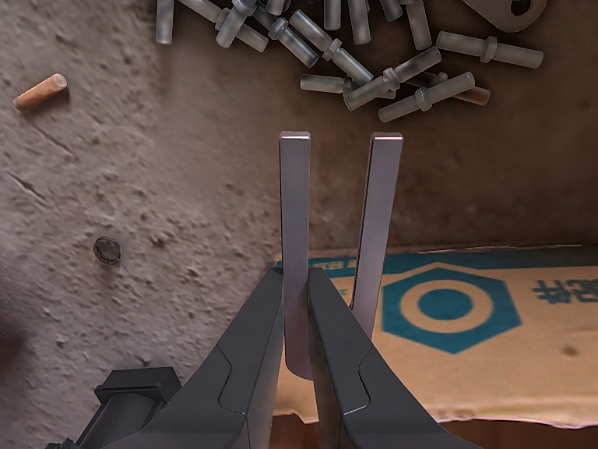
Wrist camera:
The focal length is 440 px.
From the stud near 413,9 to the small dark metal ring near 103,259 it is 266 mm.
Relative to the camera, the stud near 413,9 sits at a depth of 212 mm.
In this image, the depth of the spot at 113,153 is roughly 290 mm.
